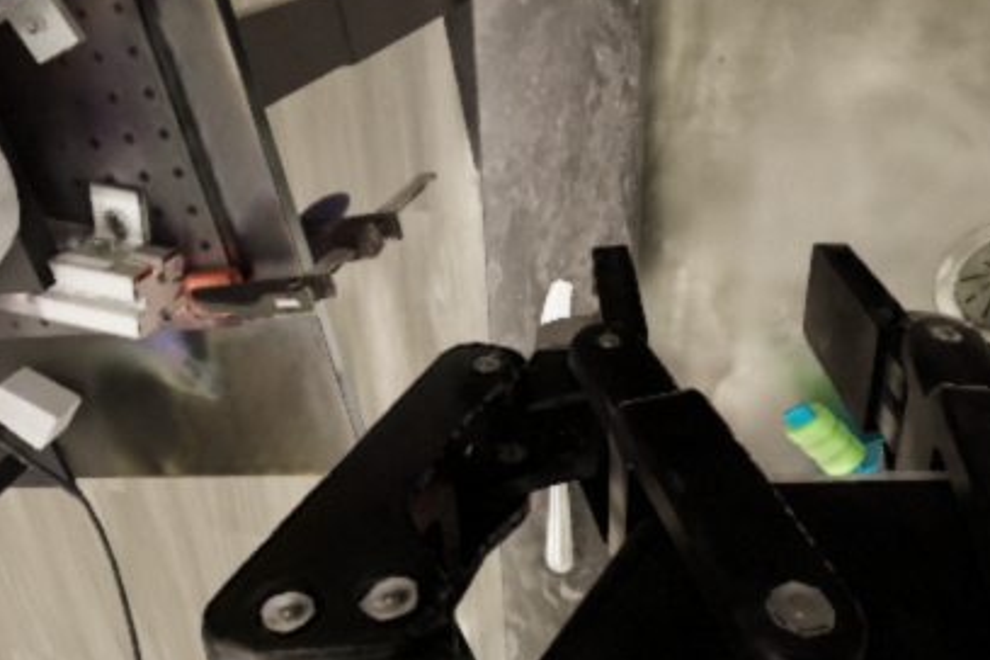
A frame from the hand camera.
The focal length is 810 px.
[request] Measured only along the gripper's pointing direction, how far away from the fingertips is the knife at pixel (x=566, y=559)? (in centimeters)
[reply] 27.1
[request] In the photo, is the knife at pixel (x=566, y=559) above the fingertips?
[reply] No.
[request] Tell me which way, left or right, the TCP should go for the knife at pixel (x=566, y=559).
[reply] left
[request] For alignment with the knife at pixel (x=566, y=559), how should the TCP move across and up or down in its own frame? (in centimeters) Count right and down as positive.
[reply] [-2.3, 34.1]
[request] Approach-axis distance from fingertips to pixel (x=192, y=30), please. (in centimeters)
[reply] 34.5
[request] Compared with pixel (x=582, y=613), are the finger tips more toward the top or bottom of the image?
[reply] Top.
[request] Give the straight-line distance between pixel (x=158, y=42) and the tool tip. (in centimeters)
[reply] 43.5
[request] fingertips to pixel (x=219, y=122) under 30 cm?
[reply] No.
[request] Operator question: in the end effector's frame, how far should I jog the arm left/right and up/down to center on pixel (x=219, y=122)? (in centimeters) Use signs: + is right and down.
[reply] [-23.8, 5.3]
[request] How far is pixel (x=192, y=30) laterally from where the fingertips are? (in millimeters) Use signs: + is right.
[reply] -244
